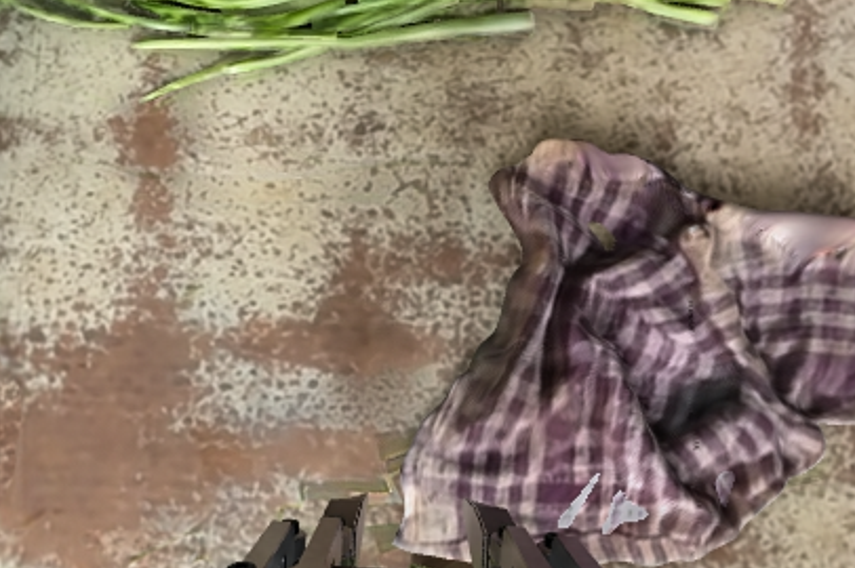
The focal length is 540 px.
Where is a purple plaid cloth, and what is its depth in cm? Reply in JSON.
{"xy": [664, 457], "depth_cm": 22.0}
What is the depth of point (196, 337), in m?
0.24
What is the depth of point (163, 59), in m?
0.25
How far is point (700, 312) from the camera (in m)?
0.23
